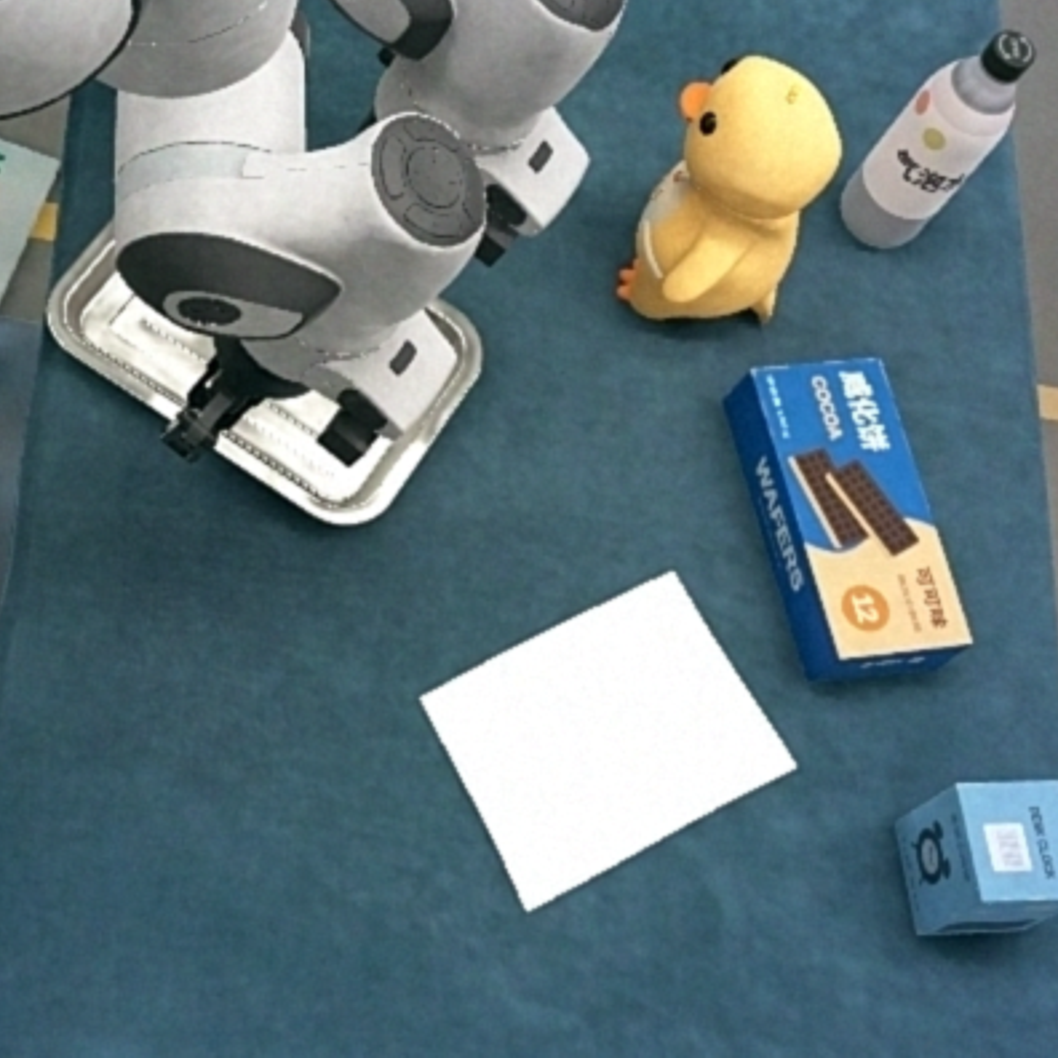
For this image, determine the depth of the yellow plush toy.
A: 2.5 metres B: 0.4 metres C: 0.7 metres D: 1.4 metres
D
Wider than 0.03 metres? I mean the bottle near (907, 193).
A: Yes B: No
A
How far does the white rectangular sheet lie from the point of view of this shot?
A: 1.9 metres B: 1.3 metres
B
